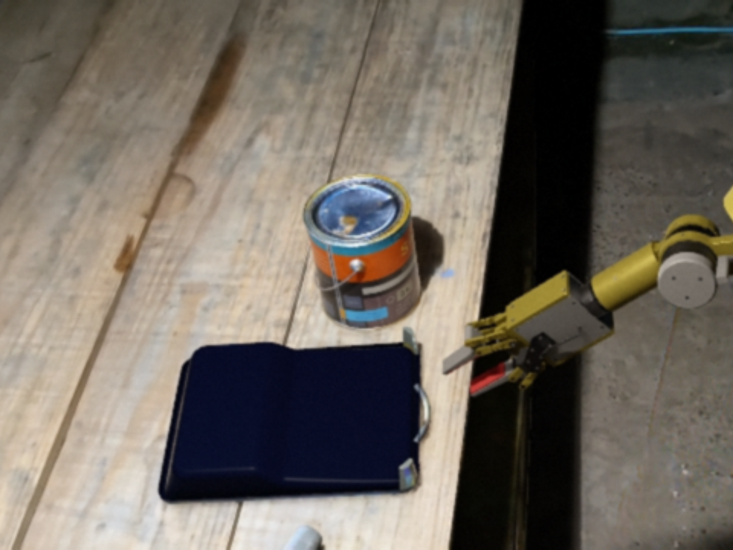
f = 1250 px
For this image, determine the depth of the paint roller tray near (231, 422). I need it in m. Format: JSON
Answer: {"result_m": 1.66}
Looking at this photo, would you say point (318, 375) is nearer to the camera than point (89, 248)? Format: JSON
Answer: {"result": true}
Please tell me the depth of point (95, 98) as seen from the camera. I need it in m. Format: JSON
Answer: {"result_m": 2.33}
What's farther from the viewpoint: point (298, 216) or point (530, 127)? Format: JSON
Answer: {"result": "point (530, 127)"}
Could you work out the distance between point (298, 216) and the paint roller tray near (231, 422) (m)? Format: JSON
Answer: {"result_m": 0.46}
